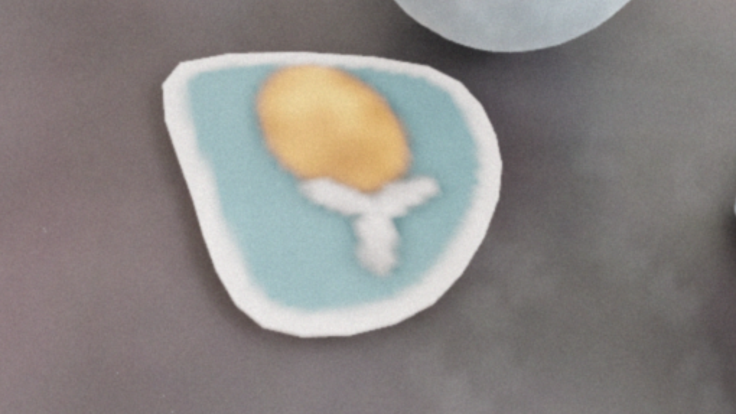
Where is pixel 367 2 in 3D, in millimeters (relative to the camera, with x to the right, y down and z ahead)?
(0, -41, 181)

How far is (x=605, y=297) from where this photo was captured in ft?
0.432

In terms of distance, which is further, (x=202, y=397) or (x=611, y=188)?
(x=611, y=188)

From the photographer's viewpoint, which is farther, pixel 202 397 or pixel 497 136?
pixel 497 136

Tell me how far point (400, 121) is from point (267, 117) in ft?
0.073

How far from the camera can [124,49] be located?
164 mm

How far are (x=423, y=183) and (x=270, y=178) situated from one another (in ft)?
0.078

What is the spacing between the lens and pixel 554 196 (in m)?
0.146

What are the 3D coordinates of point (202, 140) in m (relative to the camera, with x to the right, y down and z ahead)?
(-0.026, -0.011, 0.146)

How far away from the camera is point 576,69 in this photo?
0.559 ft

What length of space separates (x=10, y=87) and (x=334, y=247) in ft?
0.214

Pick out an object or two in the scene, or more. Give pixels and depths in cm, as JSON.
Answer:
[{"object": "sticker", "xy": [349, 207], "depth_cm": 13.9}]

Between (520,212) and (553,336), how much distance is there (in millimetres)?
24

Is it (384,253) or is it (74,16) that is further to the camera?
(74,16)

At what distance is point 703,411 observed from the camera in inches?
4.70

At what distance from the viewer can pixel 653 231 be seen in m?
0.142

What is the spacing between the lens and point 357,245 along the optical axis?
0.133 metres

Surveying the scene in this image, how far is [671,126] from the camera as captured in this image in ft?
0.527
